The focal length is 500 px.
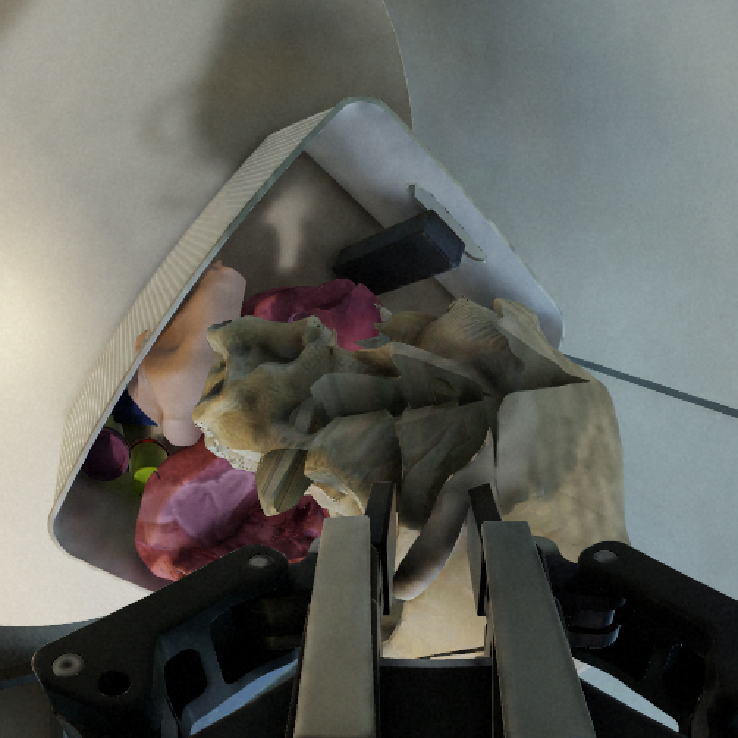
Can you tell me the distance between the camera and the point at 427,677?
69 mm

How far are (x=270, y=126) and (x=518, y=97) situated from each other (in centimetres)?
38.7

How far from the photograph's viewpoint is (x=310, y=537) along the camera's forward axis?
375 millimetres

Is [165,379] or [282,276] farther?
[282,276]

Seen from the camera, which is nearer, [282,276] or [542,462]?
[542,462]

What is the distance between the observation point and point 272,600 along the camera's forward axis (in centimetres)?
9.6

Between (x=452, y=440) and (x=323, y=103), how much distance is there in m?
0.399

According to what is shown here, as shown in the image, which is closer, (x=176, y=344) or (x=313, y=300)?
(x=176, y=344)

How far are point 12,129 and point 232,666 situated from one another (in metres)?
0.446

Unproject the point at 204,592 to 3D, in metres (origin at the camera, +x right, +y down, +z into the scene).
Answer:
(-0.032, 0.043, 0.088)

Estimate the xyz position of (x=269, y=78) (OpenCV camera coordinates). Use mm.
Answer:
(-101, -268, 408)

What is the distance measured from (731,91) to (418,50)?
1.923 feet

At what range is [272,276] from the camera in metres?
0.464

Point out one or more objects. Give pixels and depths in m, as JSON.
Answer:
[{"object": "black eraser block", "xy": [429, 256], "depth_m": 0.407}]

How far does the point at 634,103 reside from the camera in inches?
17.73

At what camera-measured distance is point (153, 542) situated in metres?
0.310

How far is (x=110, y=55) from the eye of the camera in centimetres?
34.0

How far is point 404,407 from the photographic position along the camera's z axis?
0.190m
